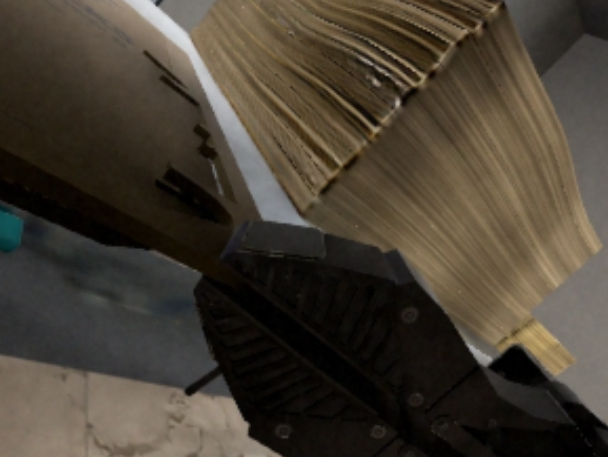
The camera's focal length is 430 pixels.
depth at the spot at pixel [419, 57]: 30 centimeters
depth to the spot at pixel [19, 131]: 9 centimeters
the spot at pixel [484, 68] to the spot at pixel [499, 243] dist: 20 centimeters
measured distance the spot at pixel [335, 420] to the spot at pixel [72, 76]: 15 centimeters
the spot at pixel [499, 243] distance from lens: 44 centimeters
